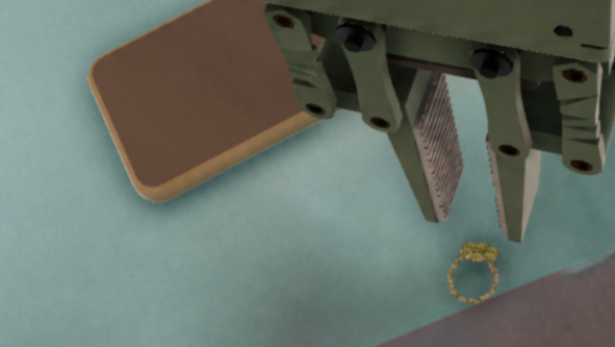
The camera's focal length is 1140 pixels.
* **line length the gold ring at <481, 248> to the surface at <142, 134>:** 14.6 centimetres
* **farther one between the surface at <449, 25> and the gold ring at <481, 248>:** the gold ring at <481, 248>
* **depth order the surface at <200, 83> vs the surface at <502, 4> - farther:** the surface at <200, 83>
* **nearer the camera, the surface at <142, 134> or the surface at <354, 44>:** the surface at <354, 44>
